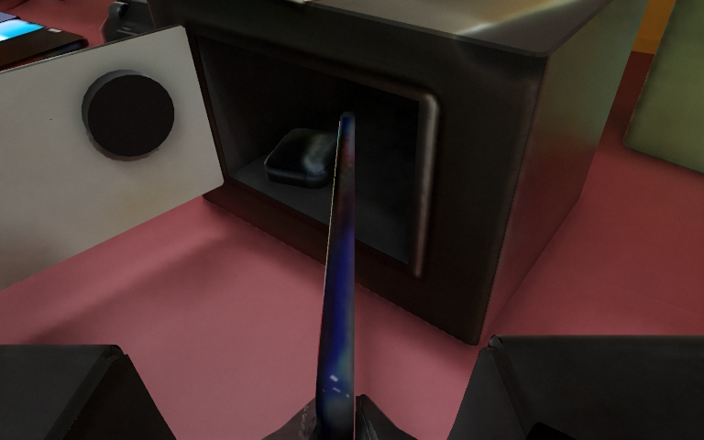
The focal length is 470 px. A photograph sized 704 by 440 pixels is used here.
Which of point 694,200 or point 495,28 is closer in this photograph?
point 495,28

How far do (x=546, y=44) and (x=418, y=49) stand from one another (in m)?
0.04

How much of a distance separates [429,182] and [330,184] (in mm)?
106

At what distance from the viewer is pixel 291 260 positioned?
0.30 meters

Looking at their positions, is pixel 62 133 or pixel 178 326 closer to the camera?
pixel 62 133

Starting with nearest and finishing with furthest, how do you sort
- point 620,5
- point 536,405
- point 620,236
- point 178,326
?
point 536,405 → point 620,5 → point 178,326 → point 620,236

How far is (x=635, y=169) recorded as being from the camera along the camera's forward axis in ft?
1.21

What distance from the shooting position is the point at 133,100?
0.23m

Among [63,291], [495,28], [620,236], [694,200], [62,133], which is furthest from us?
[694,200]

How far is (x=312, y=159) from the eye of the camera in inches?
11.51

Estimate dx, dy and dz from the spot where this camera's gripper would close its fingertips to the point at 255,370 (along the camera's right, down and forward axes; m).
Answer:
(-0.046, 0.033, 0.118)

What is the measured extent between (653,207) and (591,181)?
45 mm

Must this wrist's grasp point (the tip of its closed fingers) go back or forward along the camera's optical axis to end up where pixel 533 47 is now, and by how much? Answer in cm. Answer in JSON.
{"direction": "forward", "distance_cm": 2.7}

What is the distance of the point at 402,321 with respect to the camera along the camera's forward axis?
0.860 ft

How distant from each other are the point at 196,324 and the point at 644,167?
0.35 meters

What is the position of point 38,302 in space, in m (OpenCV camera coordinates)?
(-0.185, 0.048, 0.278)

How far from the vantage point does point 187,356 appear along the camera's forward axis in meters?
0.25

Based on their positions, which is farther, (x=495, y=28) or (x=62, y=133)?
(x=62, y=133)

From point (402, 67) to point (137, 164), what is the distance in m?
0.16

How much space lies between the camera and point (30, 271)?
246 millimetres

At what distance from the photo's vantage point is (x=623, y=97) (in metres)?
0.46

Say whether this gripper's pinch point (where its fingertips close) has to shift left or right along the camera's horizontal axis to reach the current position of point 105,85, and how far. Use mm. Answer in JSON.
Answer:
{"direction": "left", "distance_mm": 112}

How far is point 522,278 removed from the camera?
10.87 inches

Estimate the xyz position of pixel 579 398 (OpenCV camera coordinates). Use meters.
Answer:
(0.008, 0.006, 0.016)

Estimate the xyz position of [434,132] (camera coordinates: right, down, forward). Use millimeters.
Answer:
(32, -34, 185)

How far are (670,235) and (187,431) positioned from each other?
31.2cm

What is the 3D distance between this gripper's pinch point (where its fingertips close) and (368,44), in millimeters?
127
